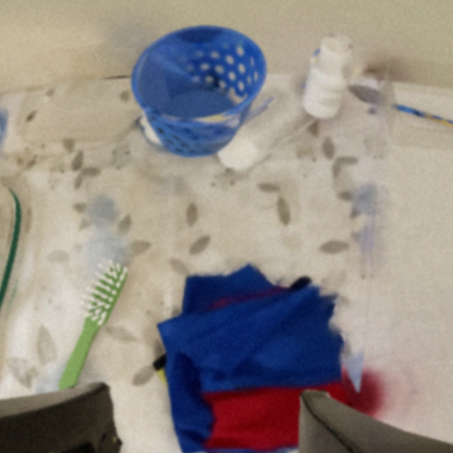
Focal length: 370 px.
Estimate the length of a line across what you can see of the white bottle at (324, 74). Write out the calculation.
Actual size ≈ 4.5 cm
Edge pixels: (308, 70), (349, 81)
Size in the image = √((349 − 308)² + (81 − 70)²) = 42 px
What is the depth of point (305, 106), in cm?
42.0
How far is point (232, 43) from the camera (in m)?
0.379
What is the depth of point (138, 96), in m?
0.336
